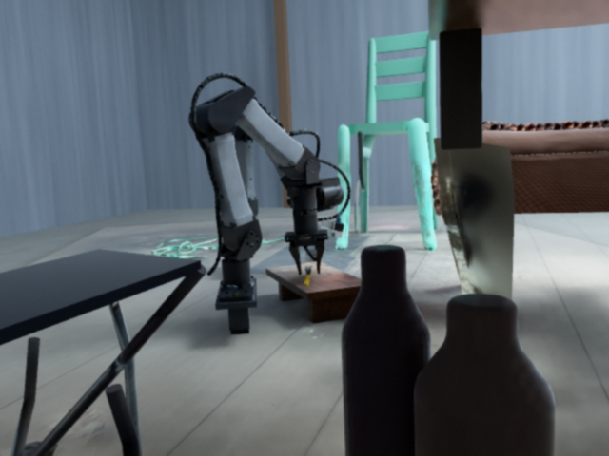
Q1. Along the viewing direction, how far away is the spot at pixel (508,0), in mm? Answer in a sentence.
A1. The spot at pixel (508,0) is at a depth of 677 millimetres.

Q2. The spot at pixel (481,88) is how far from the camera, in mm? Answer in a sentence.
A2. The camera sees the spot at pixel (481,88) at a depth of 832 millimetres.

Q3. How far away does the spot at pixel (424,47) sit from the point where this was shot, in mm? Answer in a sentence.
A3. The range from the camera to the spot at pixel (424,47) is 2537 millimetres.

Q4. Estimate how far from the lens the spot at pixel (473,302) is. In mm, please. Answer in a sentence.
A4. From the lens, the spot at pixel (473,302) is about 413 millimetres away.

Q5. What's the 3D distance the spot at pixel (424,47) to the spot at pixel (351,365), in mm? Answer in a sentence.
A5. Measured in 3D, the distance from the spot at pixel (424,47) to the spot at pixel (351,365) is 2314 millimetres.

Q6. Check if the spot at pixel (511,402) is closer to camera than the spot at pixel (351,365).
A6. Yep

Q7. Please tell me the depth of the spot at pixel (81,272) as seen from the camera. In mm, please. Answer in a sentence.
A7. By my estimate, the spot at pixel (81,272) is 613 millimetres from the camera.

